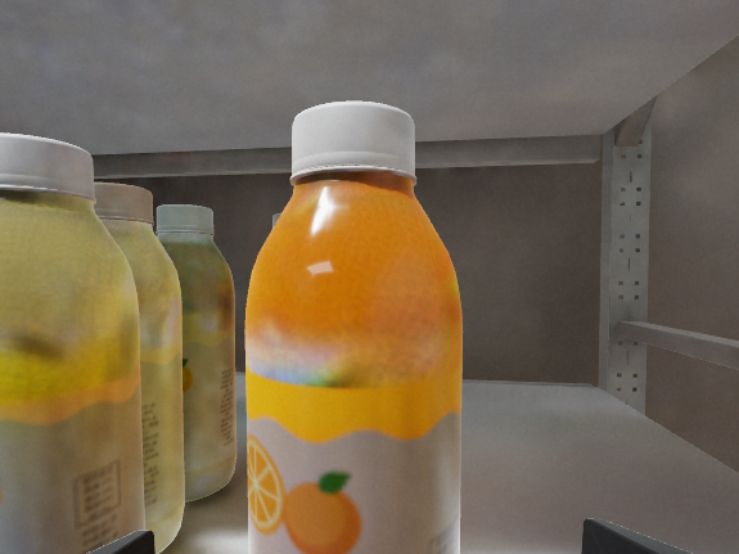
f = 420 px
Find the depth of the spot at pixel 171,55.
360 millimetres
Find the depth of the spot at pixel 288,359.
104 millimetres
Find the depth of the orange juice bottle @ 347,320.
100 millimetres
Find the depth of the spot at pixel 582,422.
441 millimetres
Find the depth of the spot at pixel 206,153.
637 millimetres
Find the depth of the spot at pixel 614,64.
387 millimetres
